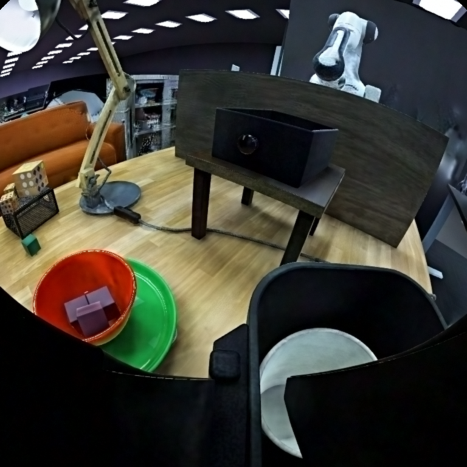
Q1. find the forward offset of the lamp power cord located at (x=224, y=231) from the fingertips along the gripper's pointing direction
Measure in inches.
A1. The lamp power cord located at (x=224, y=231): 13.0 in.

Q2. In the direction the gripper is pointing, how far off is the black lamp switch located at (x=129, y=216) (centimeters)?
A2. 31.6 cm from the fingertips.

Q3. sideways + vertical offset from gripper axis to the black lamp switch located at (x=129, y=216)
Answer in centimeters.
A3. To line the gripper up with the black lamp switch located at (x=129, y=216) in its own frame, it should move 19.7 cm to the left and 6.2 cm up.

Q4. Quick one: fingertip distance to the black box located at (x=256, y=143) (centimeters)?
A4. Around 23.3 cm, I'd say.

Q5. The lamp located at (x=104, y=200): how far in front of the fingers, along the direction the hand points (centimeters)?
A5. It's 33.7 cm.

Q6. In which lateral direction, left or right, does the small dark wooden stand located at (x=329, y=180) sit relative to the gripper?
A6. I'm going with right.

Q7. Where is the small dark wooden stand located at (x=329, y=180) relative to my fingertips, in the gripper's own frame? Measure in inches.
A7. Go 5.1 in to the right, 4.5 in up and 9.2 in forward.

